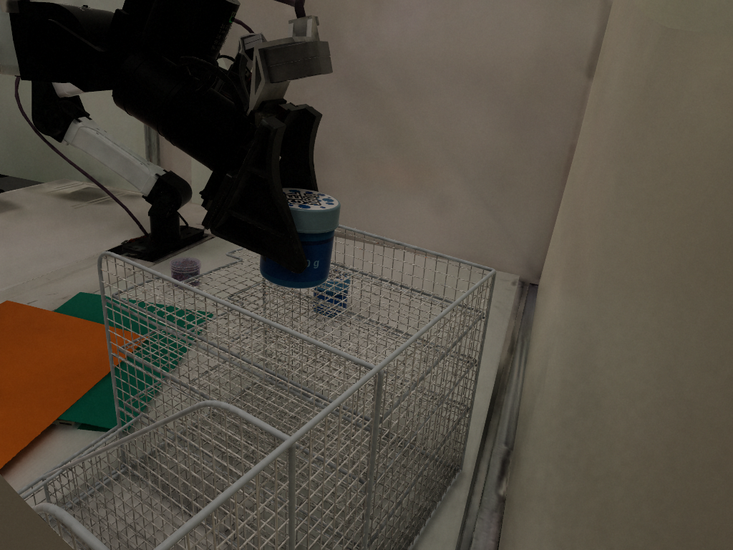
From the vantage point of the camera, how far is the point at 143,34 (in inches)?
15.91

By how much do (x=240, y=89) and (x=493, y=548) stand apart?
2.735 feet

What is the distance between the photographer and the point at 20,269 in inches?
39.26

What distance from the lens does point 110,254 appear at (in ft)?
1.50

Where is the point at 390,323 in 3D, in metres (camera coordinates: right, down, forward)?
(0.043, 0.086, 0.939)

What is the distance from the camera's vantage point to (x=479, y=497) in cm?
61.0

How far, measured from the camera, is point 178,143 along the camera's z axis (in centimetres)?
42.8

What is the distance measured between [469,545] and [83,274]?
840 millimetres

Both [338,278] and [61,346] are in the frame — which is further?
[338,278]

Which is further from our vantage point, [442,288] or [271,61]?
[442,288]

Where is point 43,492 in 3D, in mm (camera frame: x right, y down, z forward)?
(-327, 220, 533)

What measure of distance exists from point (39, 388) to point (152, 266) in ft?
1.50

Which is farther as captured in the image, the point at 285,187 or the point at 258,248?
the point at 285,187

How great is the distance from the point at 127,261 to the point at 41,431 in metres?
0.29

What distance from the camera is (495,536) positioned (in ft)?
1.80

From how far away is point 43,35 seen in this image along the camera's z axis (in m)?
0.40

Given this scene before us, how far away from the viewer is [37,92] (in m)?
1.02

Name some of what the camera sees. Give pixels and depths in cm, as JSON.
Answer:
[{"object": "white wire desk organizer", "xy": [66, 522], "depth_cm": 21.1}]
